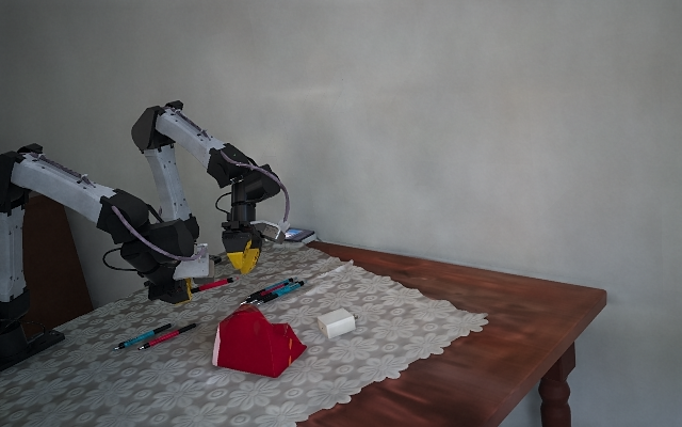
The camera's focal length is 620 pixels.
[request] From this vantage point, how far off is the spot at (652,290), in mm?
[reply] 1173 mm
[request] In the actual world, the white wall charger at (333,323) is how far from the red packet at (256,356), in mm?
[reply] 160 mm
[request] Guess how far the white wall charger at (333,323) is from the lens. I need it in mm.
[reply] 1172 mm
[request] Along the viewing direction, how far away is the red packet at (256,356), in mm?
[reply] 1098 mm
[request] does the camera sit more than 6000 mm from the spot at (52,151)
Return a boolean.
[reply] false
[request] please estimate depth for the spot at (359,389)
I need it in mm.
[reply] 994 mm
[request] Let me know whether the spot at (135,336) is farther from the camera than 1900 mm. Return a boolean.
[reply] false
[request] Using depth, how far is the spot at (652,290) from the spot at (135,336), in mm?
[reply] 1029 mm
